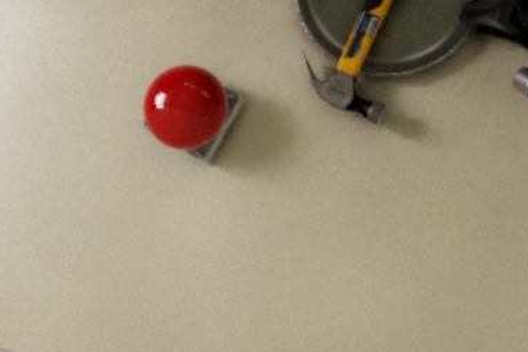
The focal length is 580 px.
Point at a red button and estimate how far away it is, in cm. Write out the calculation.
Location: (190, 120)
Edge pixels: (149, 86), (226, 130)
Span in pixels = √((226 − 149)² + (130 − 86)²) = 89 px
Actual span ≈ 9.5 cm
Depth = focal length × actual span / span in pixels = 580 × 9.5 / 89 = 61.9 cm
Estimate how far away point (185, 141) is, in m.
0.594
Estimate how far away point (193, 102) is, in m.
0.584
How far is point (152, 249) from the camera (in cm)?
63.4
